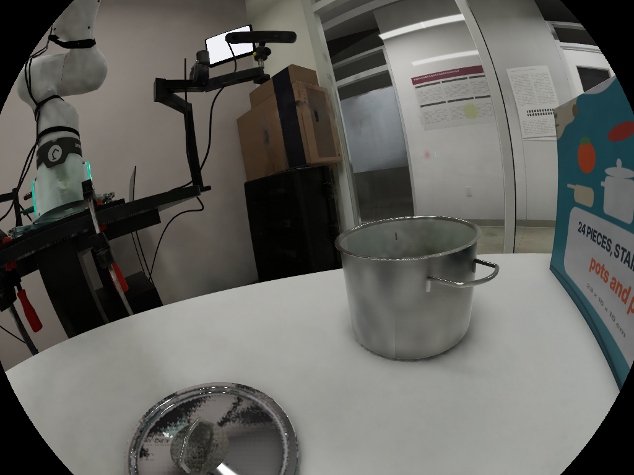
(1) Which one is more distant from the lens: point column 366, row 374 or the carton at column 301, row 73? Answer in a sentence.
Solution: Of point column 366, row 374 and the carton at column 301, row 73, the more distant from the viewpoint is the carton at column 301, row 73.
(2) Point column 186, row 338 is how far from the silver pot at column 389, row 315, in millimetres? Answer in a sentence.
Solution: Between the silver pot at column 389, row 315 and point column 186, row 338, the distance is 174 millimetres.
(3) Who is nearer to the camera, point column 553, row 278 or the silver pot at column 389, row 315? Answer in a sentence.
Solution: Of the two, point column 553, row 278 and the silver pot at column 389, row 315, the one nearest the camera is the silver pot at column 389, row 315.
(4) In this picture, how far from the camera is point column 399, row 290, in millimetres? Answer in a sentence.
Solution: Along the camera's viewing axis, point column 399, row 290 is 109 millimetres out.
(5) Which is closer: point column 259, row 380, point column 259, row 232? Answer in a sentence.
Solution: Checking point column 259, row 380 against point column 259, row 232, the one with less depth is point column 259, row 380.
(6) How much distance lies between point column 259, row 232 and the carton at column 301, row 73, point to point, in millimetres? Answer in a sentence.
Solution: The distance separating point column 259, row 232 and the carton at column 301, row 73 is roughly 1098 millimetres.
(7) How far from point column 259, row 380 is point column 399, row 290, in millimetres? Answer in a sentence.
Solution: The distance from point column 399, row 290 to point column 259, row 380 is 100 millimetres.
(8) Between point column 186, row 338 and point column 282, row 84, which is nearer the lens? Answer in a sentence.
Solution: Between point column 282, row 84 and point column 186, row 338, the lens is nearest to point column 186, row 338.
